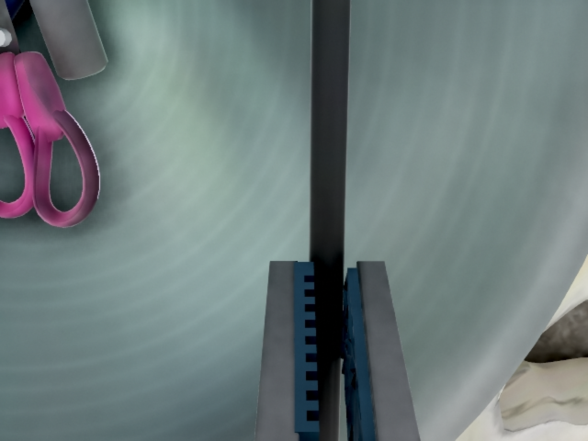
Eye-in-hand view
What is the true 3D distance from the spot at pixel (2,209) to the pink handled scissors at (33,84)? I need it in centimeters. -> 5.1 centimeters
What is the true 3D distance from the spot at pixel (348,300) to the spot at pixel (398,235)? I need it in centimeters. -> 8.6 centimeters
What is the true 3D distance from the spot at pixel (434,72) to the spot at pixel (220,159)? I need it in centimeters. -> 8.7 centimeters
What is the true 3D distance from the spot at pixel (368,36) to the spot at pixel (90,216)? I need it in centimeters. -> 13.0 centimeters
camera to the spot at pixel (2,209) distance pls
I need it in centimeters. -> 24.9 centimeters
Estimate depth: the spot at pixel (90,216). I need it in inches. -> 10.3 inches
